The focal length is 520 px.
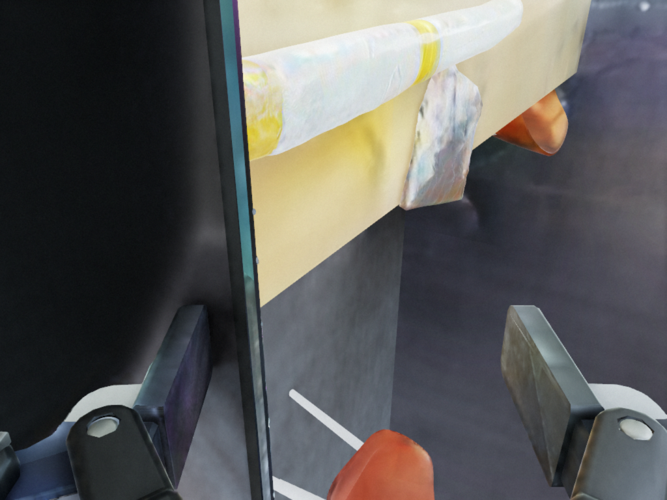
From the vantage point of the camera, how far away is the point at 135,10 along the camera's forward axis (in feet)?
0.34

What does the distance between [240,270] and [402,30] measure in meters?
0.48

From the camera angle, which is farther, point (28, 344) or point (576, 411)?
point (28, 344)

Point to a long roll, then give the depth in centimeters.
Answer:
[306, 99], 38.6 centimeters

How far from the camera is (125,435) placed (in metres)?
0.09

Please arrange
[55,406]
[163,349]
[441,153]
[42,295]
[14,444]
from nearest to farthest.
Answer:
[163,349] < [42,295] < [55,406] < [14,444] < [441,153]

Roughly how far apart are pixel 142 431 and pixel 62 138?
3.11 inches

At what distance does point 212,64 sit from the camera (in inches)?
3.92

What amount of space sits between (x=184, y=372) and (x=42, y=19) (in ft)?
0.27

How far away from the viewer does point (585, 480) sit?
0.254ft

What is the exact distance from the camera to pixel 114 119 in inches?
4.59

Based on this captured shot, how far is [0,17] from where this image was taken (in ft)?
0.39

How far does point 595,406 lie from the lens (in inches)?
3.71

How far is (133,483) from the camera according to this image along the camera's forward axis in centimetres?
7.6

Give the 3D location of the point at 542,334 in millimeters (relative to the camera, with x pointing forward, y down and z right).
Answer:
(114, 19, 46)

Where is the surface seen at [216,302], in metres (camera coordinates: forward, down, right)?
(0.126, 0.013, -0.028)

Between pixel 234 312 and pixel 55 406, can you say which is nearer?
pixel 234 312

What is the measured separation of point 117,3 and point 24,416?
171 mm

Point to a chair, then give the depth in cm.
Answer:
[376, 449], 198.2 cm
